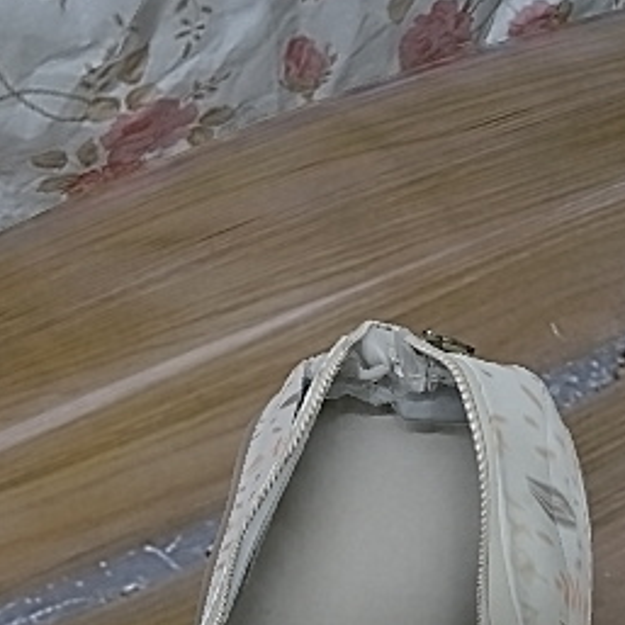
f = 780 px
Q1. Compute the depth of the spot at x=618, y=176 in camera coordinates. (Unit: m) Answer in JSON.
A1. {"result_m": 0.42}

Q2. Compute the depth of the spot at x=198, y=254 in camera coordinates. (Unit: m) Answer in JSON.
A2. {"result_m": 0.42}

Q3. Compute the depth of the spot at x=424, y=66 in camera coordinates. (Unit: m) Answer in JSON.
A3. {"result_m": 0.53}

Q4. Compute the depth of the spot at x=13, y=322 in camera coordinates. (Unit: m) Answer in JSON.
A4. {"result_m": 0.41}

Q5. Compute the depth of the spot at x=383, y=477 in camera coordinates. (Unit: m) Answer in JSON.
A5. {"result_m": 0.20}

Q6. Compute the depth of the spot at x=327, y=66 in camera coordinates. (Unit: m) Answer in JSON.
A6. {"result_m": 0.50}

